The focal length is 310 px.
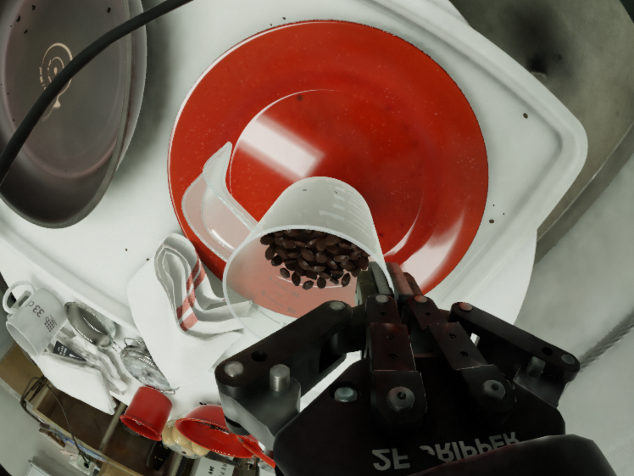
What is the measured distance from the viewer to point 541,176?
218mm

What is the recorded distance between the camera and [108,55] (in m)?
0.201

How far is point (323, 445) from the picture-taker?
0.061 metres

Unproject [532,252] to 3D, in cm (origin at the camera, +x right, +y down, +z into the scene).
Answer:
(21.7, 1.5, 26.3)

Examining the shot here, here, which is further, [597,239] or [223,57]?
[597,239]

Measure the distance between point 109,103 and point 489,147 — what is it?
332 mm

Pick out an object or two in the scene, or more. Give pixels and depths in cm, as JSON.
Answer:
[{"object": "white mug", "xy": [30, 318], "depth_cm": 34.0}, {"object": "red mug", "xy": [152, 414], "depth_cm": 45.5}]

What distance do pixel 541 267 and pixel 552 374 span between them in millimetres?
1140

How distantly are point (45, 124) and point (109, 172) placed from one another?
0.164 meters

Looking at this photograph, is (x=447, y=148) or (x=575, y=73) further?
(x=575, y=73)

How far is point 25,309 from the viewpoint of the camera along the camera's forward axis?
1.125 ft

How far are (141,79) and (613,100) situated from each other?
4.443 feet

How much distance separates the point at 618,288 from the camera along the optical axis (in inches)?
23.77

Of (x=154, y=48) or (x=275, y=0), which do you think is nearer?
(x=275, y=0)

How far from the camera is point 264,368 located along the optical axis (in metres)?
0.084

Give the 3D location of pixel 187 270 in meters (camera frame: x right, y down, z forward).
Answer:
(-0.117, 0.029, 0.267)

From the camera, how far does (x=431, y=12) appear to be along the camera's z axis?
0.502ft

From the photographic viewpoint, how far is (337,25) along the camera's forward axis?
0.167 m
